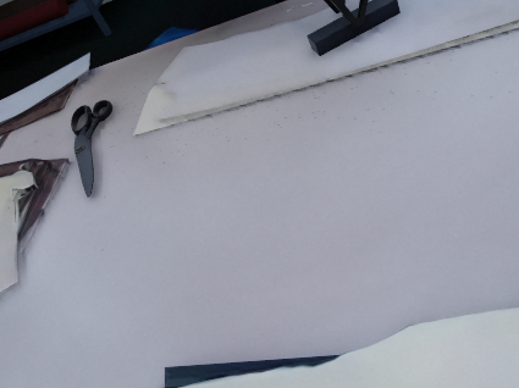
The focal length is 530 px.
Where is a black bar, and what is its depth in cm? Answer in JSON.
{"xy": [333, 38], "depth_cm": 83.8}
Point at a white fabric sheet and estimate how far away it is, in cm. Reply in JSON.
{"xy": [457, 6], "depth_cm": 78.9}
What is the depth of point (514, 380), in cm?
37.8
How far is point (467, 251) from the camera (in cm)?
50.7
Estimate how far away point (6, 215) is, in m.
0.847
